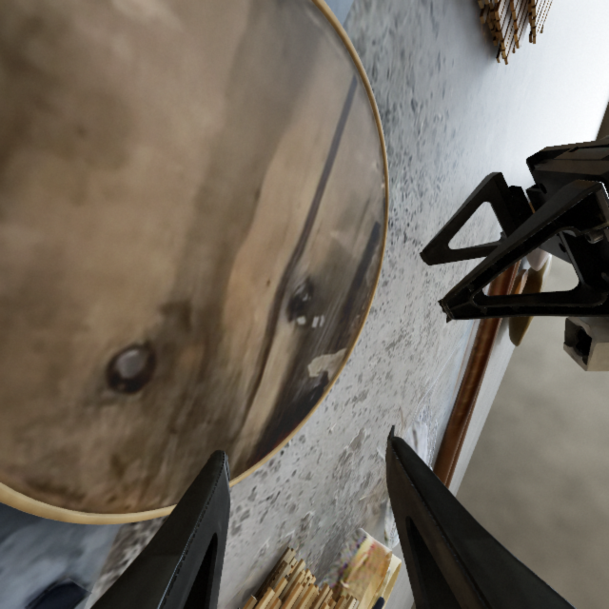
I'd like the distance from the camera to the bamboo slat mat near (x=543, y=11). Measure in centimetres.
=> 36.2
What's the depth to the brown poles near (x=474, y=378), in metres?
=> 0.955
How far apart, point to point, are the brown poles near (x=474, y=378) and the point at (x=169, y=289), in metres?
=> 1.013
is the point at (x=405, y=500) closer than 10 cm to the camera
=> yes
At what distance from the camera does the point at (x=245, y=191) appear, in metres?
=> 0.167
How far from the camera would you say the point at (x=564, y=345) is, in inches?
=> 8.9
